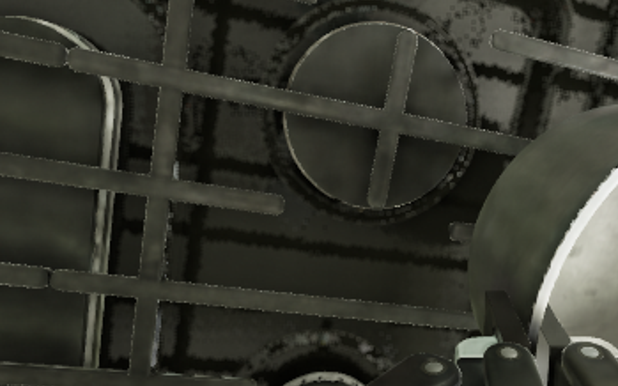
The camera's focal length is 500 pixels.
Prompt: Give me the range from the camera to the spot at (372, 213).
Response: approximately 31.8cm

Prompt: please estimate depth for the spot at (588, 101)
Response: approximately 29.2cm

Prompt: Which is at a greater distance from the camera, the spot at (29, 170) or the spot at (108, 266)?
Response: the spot at (108, 266)

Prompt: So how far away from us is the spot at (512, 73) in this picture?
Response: approximately 30.8cm

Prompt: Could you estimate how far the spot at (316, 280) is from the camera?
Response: approximately 33.0cm

